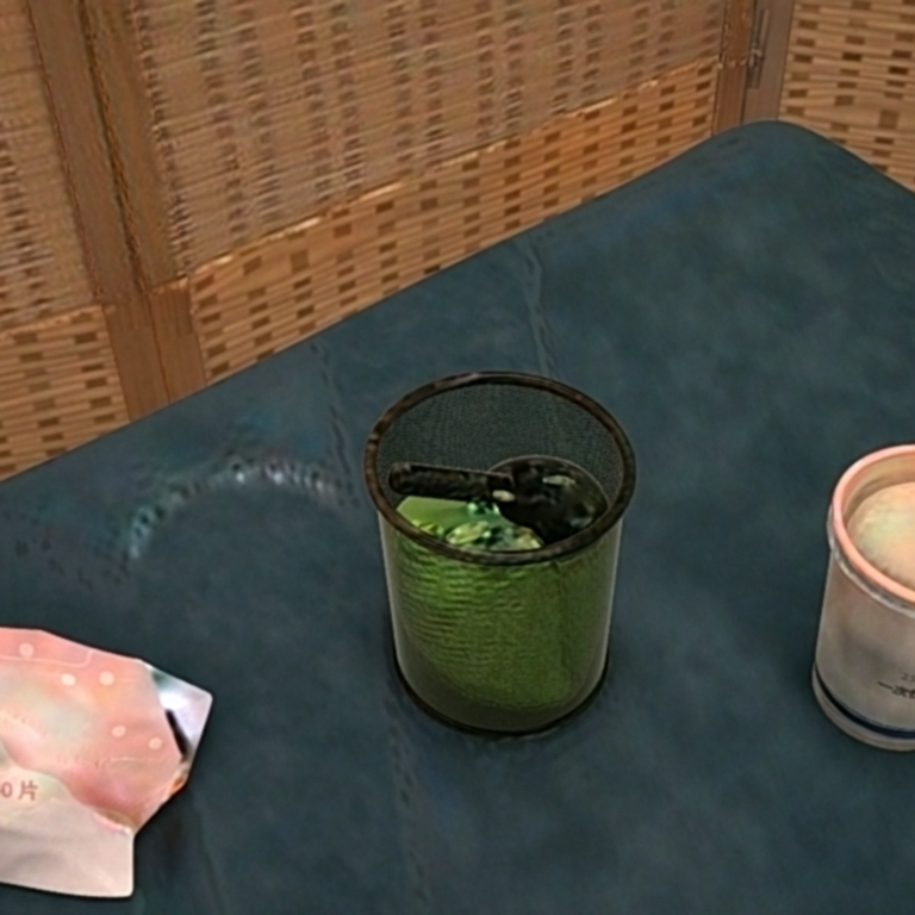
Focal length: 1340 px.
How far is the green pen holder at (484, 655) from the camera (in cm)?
48.6
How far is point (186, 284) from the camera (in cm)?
84.3
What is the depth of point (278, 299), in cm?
90.2
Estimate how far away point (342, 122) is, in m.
0.850
